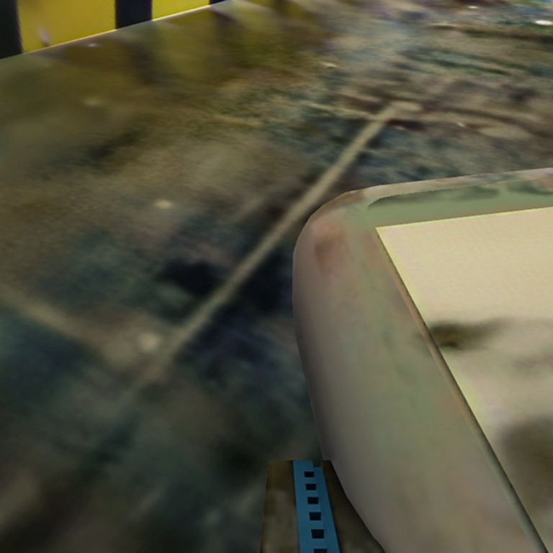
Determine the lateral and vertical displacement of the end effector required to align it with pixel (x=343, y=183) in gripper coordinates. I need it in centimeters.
5.1 right, 11.2 up

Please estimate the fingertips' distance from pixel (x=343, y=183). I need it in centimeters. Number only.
28.7

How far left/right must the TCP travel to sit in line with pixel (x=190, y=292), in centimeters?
5.9 left

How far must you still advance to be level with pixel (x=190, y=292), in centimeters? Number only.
15.8

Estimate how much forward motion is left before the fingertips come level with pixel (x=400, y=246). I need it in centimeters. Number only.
1.2

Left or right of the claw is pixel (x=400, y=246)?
right

